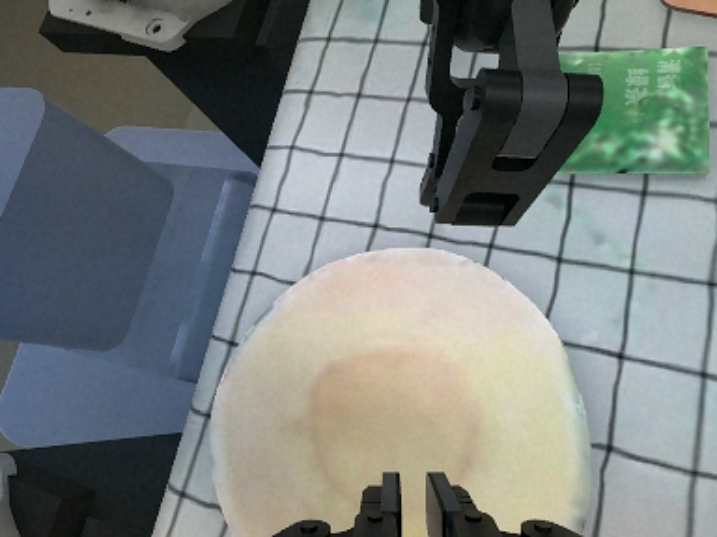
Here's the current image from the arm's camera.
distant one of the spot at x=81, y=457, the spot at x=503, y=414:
spot at x=81, y=457
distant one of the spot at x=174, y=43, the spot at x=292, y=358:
spot at x=174, y=43
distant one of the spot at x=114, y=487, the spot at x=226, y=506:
spot at x=114, y=487
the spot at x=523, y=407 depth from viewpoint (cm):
23.1
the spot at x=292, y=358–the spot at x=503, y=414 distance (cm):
12.6
